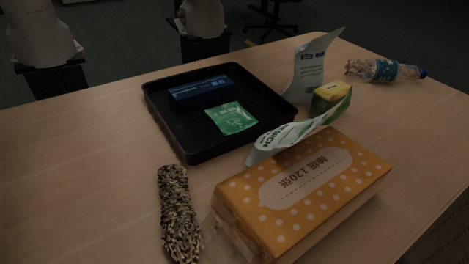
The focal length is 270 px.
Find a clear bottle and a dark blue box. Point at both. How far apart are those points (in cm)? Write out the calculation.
Clear bottle: at (390, 68), depth ≈ 74.5 cm
Dark blue box: at (195, 98), depth ≈ 61.2 cm
Difference across the image ≈ 53.5 cm
Depth difference = 74.5 − 61.2 = 13.3 cm
Distance = √(difference across the image² + depth difference²) = √(53.5² + 13.3²) = 55.1 cm
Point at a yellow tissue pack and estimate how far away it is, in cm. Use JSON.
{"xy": [250, 226], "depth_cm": 33.7}
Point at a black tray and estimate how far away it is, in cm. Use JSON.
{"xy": [192, 128], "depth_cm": 58.2}
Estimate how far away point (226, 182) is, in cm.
38.8
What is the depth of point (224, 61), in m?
0.835
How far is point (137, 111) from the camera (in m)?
0.624
